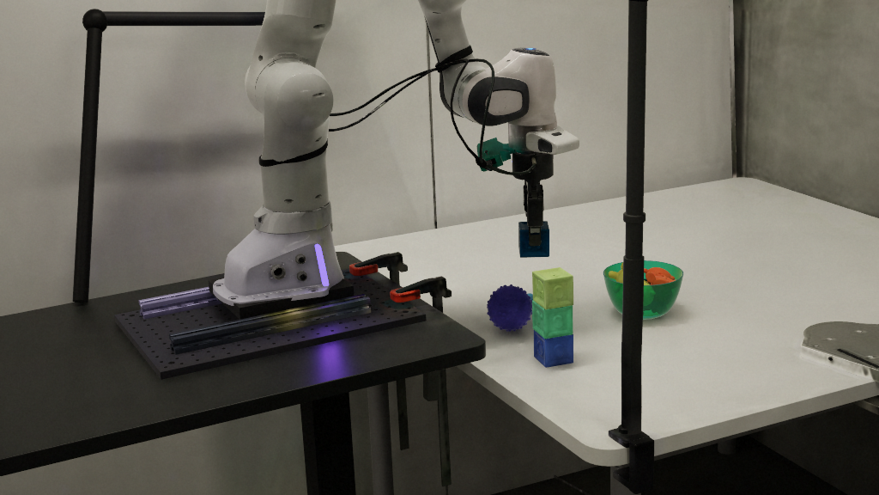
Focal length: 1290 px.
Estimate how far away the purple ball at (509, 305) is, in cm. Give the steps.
Actual span ≈ 8.5 cm
Endpoints: (509, 285), (509, 331)
Span in the image = 331 − 285 = 46 px
Distance = focal length × actual span ÷ span in the image = 1290 × 8.5 ÷ 46 = 238.4 cm
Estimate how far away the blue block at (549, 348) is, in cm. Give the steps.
Actual span ≈ 7.2 cm
Endpoints: (533, 348), (573, 348)
Span in the image = 573 − 533 = 40 px
Distance = focal length × actual span ÷ span in the image = 1290 × 7.2 ÷ 40 = 232.2 cm
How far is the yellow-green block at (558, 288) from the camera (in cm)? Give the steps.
Actual span ≈ 7.2 cm
Endpoints: (533, 288), (573, 288)
Span in the image = 573 − 533 = 40 px
Distance = focal length × actual span ÷ span in the image = 1290 × 7.2 ÷ 40 = 232.2 cm
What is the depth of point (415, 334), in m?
2.122
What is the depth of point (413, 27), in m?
2.922
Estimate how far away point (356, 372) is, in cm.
198.1
